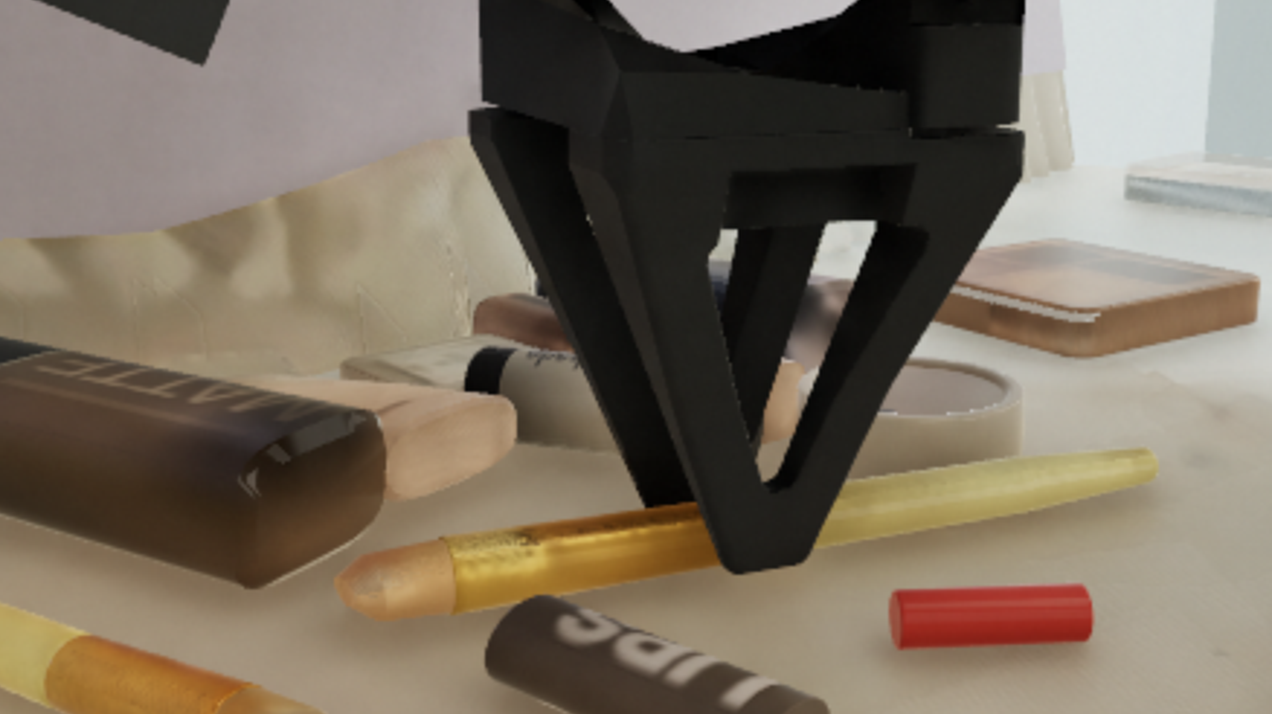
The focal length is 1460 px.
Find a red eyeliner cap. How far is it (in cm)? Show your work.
Position in the image: (1009, 616)
Edge pixels: (889, 620), (1091, 611)
Size in the image = √((1091 - 889)² + (620 - 611)²) = 202 px
Actual size ≈ 3.1 cm
Depth = focal length · actual size / size in the image = 1460 · 3.1 / 202 = 22.4 cm
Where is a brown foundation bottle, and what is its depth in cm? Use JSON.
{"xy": [216, 468], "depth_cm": 24.1}
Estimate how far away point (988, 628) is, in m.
0.223
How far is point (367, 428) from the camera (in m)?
0.262
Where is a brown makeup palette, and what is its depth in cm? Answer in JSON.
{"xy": [1012, 285], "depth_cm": 42.1}
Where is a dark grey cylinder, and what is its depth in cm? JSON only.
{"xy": [681, 706], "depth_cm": 18.6}
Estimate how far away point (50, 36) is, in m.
0.353
